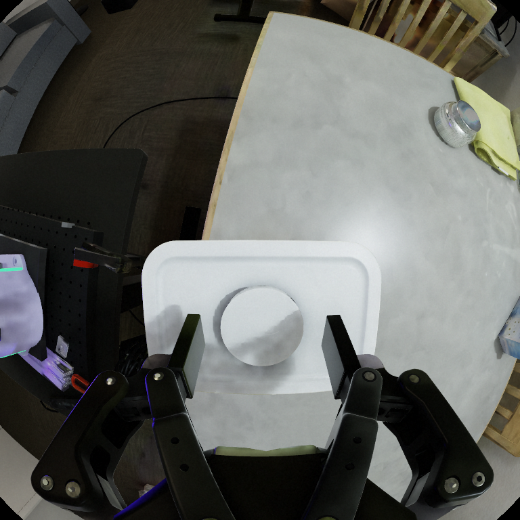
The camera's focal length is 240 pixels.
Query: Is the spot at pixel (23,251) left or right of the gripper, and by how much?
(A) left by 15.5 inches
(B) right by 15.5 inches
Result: A
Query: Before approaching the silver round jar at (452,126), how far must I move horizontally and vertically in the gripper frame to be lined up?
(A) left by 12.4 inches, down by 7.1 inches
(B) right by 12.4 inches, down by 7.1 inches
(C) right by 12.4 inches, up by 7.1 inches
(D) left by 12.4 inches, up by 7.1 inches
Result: C
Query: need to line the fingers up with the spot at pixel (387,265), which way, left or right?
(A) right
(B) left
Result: A
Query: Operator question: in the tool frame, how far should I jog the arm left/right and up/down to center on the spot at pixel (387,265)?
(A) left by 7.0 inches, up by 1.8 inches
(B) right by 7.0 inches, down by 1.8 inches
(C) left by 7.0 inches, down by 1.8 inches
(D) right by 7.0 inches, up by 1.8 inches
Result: B
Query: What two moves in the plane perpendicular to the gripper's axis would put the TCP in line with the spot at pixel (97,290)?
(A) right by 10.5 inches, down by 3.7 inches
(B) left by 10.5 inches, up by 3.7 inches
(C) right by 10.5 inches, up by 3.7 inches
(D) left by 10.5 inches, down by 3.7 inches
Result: D
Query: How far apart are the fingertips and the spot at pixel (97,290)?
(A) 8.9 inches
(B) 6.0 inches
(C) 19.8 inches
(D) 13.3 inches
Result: D
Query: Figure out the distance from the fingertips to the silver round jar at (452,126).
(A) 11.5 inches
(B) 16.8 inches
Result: B
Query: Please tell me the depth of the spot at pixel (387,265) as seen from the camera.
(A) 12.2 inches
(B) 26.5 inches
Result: A
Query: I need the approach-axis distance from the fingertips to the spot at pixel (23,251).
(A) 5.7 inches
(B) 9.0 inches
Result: A
